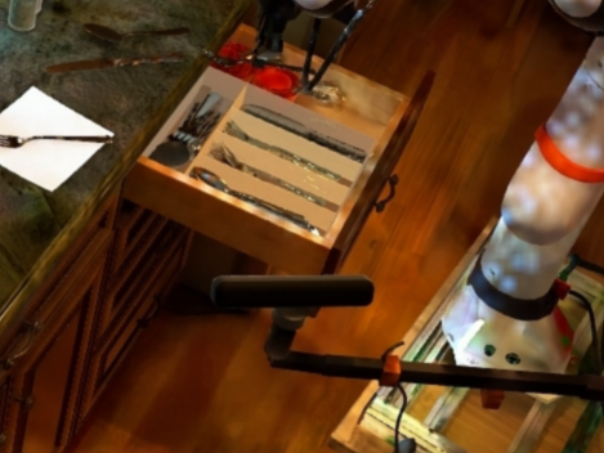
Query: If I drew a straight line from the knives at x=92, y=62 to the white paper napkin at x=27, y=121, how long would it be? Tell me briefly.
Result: 0.6 ft
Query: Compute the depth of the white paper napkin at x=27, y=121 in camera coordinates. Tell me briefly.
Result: Close to 6.4 ft.
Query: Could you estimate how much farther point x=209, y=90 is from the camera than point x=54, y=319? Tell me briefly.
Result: 1.1 ft more distance.
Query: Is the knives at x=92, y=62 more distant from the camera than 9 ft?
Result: No.
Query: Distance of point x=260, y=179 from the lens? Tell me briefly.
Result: About 7.2 ft.
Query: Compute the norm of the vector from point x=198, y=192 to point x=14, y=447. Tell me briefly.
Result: About 1.7 ft.
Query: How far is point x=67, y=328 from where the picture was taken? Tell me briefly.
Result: The depth is 6.9 ft.
